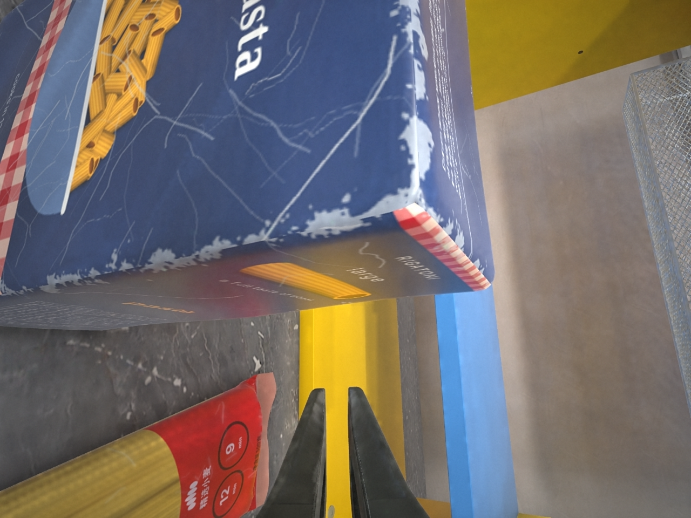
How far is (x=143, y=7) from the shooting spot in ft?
0.377

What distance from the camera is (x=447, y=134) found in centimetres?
8.0

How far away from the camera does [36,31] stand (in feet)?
0.515

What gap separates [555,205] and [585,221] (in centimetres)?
4.6

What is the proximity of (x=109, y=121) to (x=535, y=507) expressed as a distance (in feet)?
2.086

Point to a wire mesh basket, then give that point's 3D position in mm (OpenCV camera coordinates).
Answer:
[646,177], at (365, -99, 475)

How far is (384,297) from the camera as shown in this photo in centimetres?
12.3

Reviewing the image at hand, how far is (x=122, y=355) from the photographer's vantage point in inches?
8.42

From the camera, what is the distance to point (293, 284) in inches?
3.97

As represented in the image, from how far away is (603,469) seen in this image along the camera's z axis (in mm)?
493

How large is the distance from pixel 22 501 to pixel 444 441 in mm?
552

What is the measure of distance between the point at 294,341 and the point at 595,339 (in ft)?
1.380

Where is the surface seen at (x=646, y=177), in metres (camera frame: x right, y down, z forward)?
(0.365, -0.099, 0.475)

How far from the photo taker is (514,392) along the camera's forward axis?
55.9cm

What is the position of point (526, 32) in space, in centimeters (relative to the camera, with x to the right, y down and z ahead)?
(19.2, -24.1, 41.6)

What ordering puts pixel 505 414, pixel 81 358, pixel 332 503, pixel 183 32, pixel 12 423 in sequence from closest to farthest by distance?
pixel 183 32, pixel 12 423, pixel 81 358, pixel 332 503, pixel 505 414

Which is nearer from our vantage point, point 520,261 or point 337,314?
point 337,314

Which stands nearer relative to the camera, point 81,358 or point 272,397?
point 81,358
